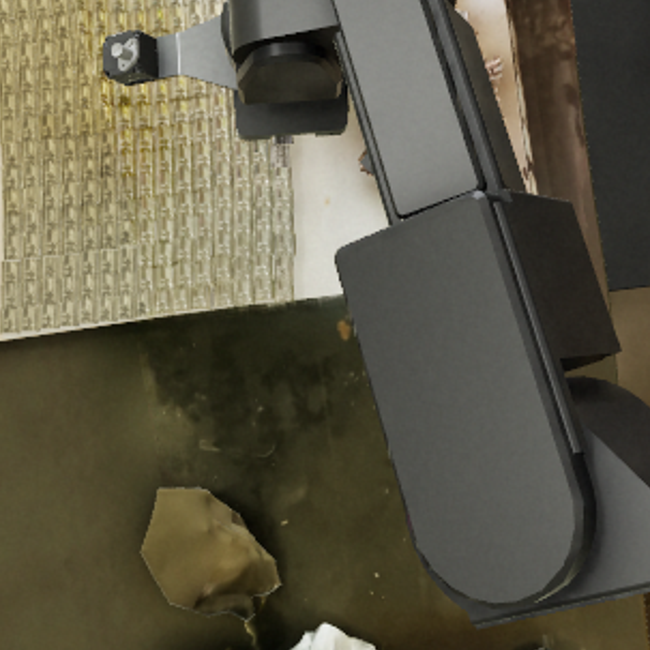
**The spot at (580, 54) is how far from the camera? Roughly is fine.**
about 1.40m

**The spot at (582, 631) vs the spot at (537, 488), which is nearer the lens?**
the spot at (537, 488)

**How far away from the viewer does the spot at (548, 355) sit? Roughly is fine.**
about 0.50m

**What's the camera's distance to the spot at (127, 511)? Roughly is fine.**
about 0.86m

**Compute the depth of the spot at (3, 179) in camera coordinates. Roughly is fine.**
about 0.81m

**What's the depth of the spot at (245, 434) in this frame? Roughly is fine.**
about 0.86m

